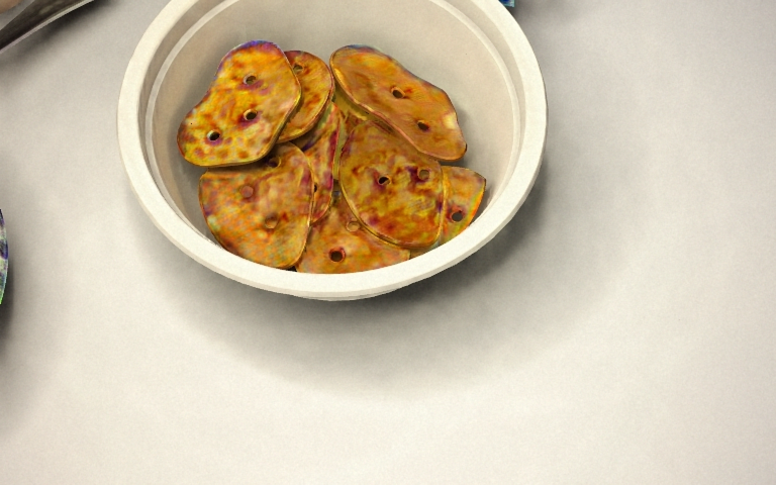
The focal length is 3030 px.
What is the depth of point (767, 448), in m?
1.085
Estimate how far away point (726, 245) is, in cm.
113.0
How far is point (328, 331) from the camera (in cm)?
111.2
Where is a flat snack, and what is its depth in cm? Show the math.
Location: (417, 207)
Edges: (341, 152), (441, 223)
Size in the image = sqrt((441 - 341)^2 + (223 - 152)^2) = 123 px
Real size ≈ 4.7 cm
Depth = focal length * real size / size in the image = 3030 * 4.7 / 123 = 115.8 cm
